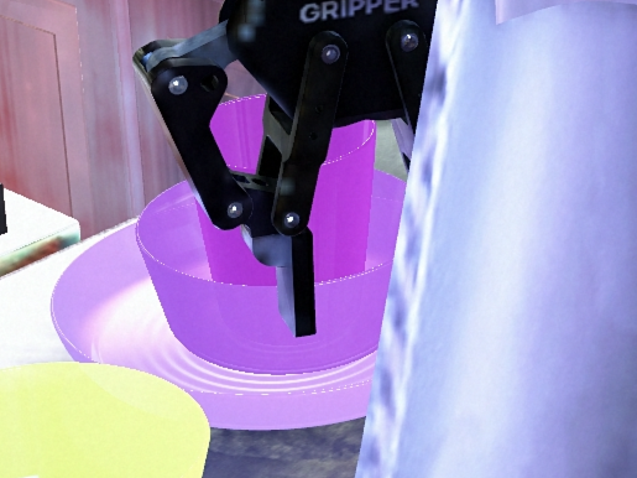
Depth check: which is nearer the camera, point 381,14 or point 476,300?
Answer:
point 476,300
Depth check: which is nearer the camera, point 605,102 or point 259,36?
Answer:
point 605,102
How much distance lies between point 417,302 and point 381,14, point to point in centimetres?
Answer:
about 28.2 cm
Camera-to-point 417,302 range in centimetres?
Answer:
about 60.7 cm
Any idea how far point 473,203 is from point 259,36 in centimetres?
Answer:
about 27.0 cm
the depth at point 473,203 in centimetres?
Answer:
about 60.9 cm
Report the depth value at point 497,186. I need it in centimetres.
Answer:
about 61.5 cm
